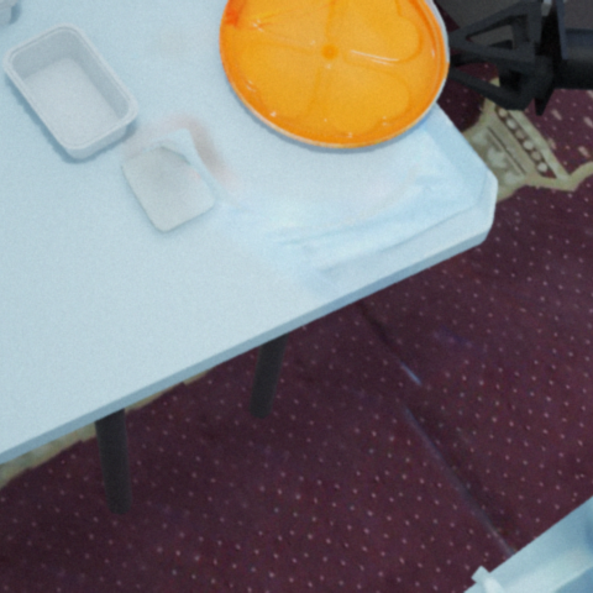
width (the flat pale square) - 6 centimetres
the flat pale square at [179, 194] to the plastic container at [92, 109] dist - 11 centimetres
approx. length of the plastic container at [92, 109] - 11 centimetres
grip width for the plastic container at [92, 109] - 7 centimetres
